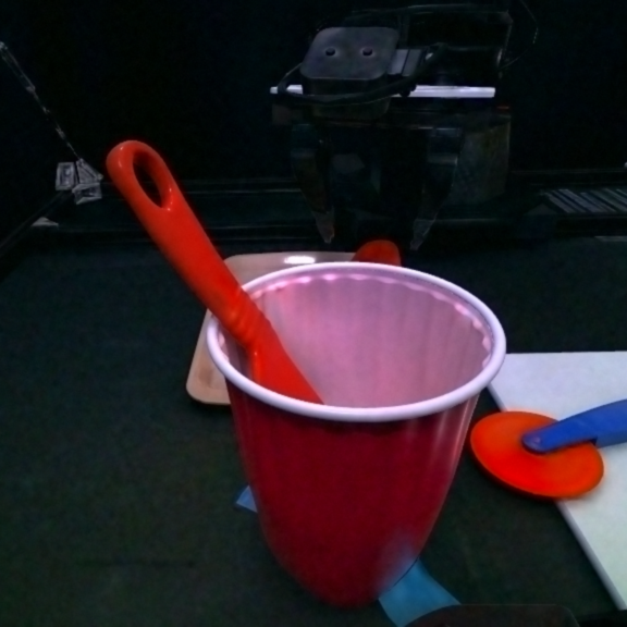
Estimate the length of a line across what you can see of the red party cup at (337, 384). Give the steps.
Actual size ≈ 12.2 cm
Edges: (268, 546), (388, 265)
Size in the image = √((388 − 268)² + (546 − 265)²) = 306 px
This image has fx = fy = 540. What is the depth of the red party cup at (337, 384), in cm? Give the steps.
Depth = focal length × actual size ÷ size in the image = 540 × 12.2 ÷ 306 = 21.5 cm
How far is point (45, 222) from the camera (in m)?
0.57
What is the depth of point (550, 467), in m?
0.25
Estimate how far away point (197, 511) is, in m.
0.25
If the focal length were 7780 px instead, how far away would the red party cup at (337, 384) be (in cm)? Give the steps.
Depth = focal length × actual size ÷ size in the image = 7780 × 12.2 ÷ 306 = 310.2 cm
